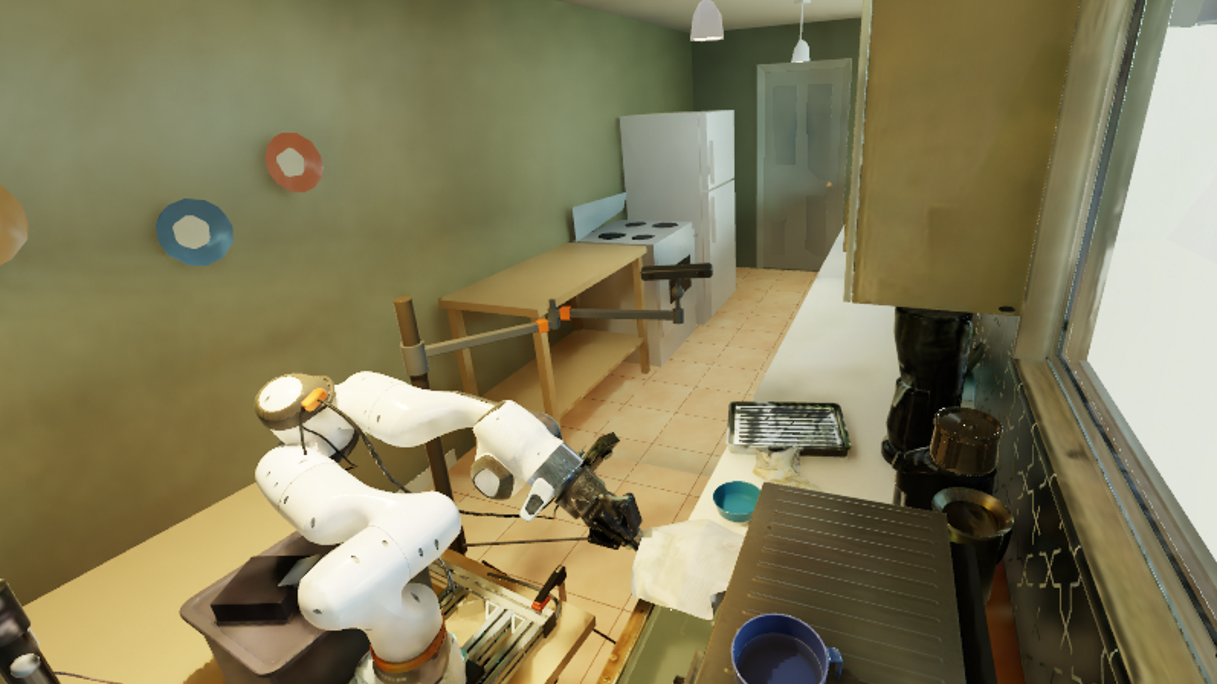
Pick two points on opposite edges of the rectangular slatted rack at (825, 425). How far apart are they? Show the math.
Real size ≈ 28.6 cm
Edges: (734, 425), (837, 428)
Apparent size = sqrt((837 - 734)^2 + (428 - 425)^2) = 103 px
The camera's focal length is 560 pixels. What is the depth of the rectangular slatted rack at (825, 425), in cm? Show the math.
Depth = focal length * real size / apparent size = 560 * 28.6 / 103 = 155.5 cm
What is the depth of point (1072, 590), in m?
0.737
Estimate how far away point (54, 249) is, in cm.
158.1
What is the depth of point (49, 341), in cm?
158.9
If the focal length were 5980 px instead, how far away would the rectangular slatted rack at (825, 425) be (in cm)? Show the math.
Depth = focal length * real size / apparent size = 5980 * 28.6 / 103 = 1660.5 cm
